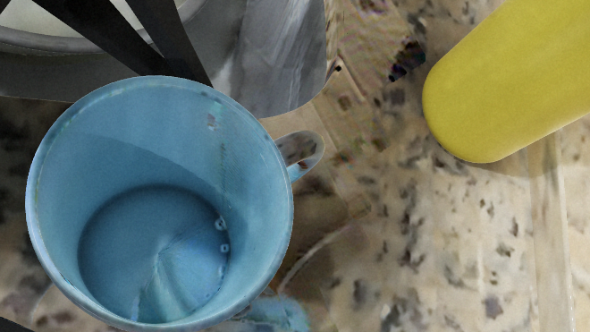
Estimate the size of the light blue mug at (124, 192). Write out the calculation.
Physical span ≈ 7.6 cm
Endpoints: (34, 158), (285, 253)
Apparent span = √((285 − 34)² + (253 − 158)²) = 268 px
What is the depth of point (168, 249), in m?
0.246
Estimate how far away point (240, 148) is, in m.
0.203
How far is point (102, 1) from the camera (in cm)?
21.6
